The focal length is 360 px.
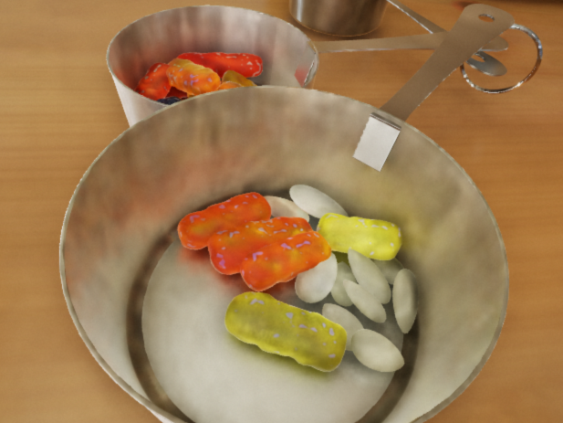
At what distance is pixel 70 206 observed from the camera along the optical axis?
67 millimetres

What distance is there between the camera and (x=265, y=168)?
12.0 cm

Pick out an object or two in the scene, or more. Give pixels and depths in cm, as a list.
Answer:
- red jelly sweet (152, 78): 14.5 cm
- pumpkin seed (382, 291): 10.2 cm
- yellow-green jelly sweet (252, 315): 9.1 cm
- orange jelly sweet (231, 250): 10.3 cm

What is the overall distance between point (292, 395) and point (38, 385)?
6.1 centimetres

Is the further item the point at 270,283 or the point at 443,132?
the point at 443,132

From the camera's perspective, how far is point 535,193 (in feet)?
0.47

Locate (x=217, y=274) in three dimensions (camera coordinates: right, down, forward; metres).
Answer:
(-0.019, 0.019, 0.107)

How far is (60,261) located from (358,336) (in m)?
0.07

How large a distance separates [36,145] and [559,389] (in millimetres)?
185

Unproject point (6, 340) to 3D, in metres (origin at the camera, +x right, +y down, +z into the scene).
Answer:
(-0.070, 0.033, 0.092)

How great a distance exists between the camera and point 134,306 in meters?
0.10

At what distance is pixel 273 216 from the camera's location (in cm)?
12.0

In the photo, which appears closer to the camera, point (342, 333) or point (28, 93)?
point (342, 333)

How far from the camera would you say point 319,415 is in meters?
0.09

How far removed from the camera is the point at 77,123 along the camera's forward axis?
0.15m

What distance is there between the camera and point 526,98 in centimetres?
18.8

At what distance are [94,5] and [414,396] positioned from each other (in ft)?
0.83

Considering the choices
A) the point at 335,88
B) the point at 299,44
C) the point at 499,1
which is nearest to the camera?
the point at 299,44
